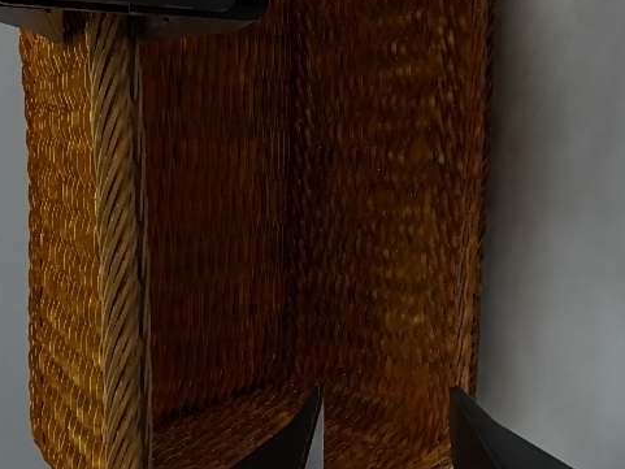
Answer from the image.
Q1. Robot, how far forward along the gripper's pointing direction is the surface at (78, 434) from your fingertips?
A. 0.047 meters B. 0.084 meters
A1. A. 0.047 meters

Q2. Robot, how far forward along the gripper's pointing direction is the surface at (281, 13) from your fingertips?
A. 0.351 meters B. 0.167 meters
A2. B. 0.167 meters

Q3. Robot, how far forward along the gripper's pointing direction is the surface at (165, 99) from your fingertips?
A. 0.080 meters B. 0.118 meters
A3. B. 0.118 meters

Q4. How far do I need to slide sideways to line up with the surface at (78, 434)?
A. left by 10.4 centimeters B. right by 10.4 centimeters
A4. A. left by 10.4 centimeters

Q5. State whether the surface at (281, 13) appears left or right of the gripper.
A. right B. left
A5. B. left

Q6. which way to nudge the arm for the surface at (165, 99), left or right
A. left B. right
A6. A. left

